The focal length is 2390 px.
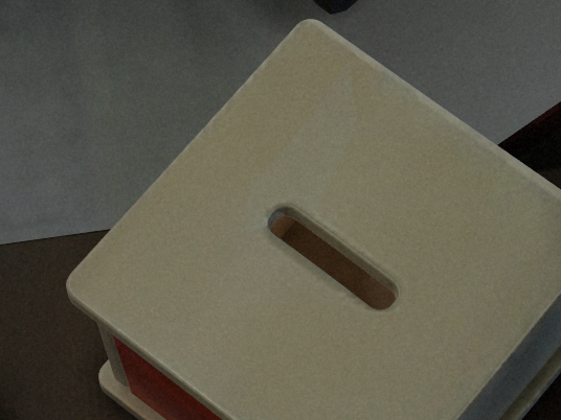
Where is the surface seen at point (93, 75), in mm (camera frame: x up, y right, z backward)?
(103, -143, -1835)

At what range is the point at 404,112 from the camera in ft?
3.02

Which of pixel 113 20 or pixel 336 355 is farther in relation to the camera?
pixel 113 20

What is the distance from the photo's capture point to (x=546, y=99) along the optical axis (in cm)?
181.9

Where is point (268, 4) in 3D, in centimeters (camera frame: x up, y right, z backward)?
(15.9, -0.9, -185.7)

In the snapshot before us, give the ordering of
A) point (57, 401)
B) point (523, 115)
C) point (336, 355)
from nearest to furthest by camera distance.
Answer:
1. point (336, 355)
2. point (57, 401)
3. point (523, 115)

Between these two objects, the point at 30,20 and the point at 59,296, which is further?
the point at 30,20

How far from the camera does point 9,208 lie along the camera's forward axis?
70.55 inches

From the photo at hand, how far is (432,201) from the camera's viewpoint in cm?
90.6

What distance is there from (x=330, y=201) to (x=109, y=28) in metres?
0.96

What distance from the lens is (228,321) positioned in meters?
0.89

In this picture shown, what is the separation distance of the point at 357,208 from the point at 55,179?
91.7 cm

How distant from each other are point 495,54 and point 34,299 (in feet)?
2.88

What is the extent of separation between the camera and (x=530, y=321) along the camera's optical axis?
2.902 ft

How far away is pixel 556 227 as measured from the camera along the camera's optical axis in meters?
0.90

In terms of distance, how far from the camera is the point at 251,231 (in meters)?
0.90
